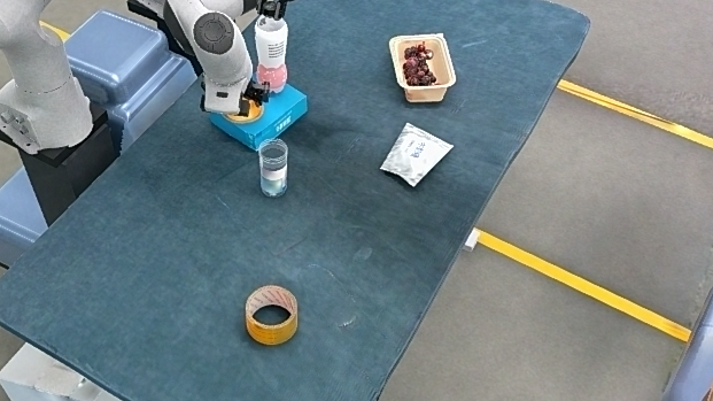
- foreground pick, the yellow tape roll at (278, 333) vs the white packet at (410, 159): The yellow tape roll.
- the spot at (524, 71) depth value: 1.89 meters.
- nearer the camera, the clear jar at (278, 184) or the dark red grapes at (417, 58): The clear jar.
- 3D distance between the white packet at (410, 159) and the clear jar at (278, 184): 0.28 meters.
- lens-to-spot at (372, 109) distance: 1.77 meters.
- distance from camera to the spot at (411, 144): 1.66 meters.
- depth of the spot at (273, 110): 1.67 meters.
